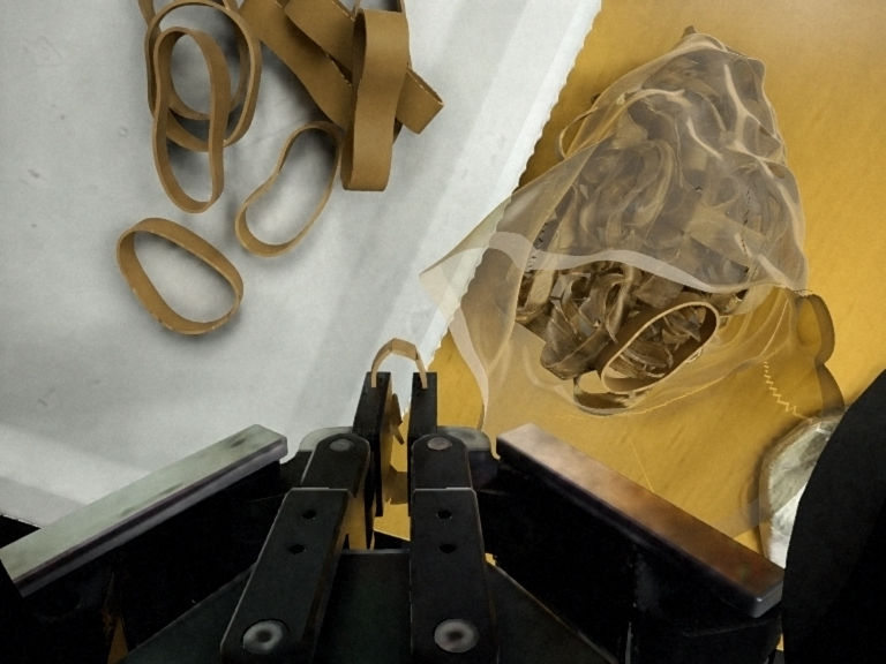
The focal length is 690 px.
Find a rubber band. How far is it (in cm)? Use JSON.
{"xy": [358, 160], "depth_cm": 21.2}
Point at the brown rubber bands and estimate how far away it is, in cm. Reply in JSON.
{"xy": [254, 46], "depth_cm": 21.7}
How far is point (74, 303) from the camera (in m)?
0.269
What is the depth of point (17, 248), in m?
0.260
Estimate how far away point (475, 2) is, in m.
0.230
